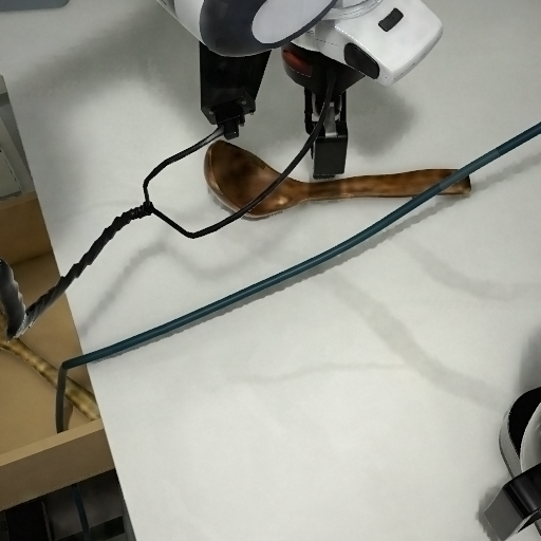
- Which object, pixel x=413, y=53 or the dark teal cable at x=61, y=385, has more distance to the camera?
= dark teal cable at x=61, y=385
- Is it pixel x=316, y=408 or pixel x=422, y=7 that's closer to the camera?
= pixel x=422, y=7
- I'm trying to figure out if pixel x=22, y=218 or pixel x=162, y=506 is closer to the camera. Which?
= pixel x=162, y=506
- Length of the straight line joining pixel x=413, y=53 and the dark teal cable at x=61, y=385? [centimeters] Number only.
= 47.7
